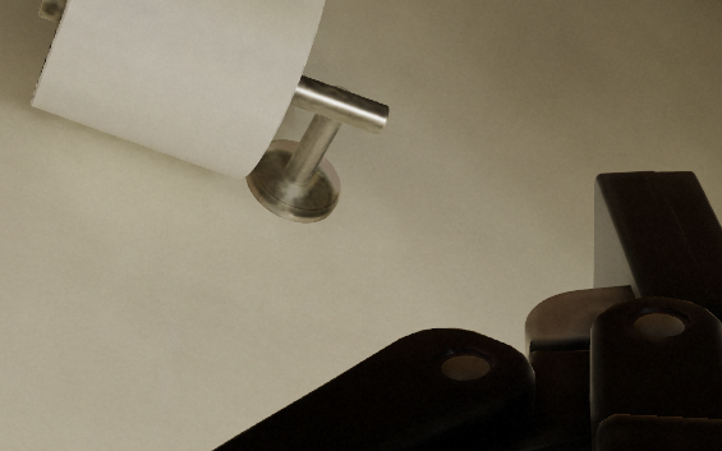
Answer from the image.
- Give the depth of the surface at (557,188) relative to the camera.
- about 809 millimeters
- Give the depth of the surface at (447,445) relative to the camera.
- about 116 millimeters
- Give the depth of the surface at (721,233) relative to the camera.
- about 152 millimeters
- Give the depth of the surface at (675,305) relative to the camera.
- about 130 millimeters
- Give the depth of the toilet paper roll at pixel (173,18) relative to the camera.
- about 603 millimeters
